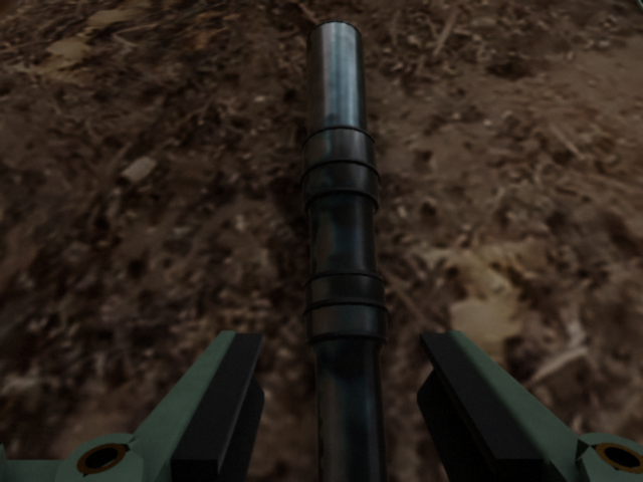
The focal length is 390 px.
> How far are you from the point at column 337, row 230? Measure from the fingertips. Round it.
7 centimeters.
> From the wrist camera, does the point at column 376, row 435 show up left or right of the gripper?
Right.
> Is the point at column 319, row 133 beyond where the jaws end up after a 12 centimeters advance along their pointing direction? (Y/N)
N.
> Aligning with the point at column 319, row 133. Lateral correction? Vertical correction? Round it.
Left by 1 centimeter / up by 7 centimeters.
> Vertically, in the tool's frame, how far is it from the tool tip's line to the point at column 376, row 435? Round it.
Down by 3 centimeters.
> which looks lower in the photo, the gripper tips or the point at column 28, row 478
In the photo, the point at column 28, row 478 appears lower than the gripper tips.
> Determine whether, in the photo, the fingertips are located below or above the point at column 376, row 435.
In the photo, the fingertips are above the point at column 376, row 435.
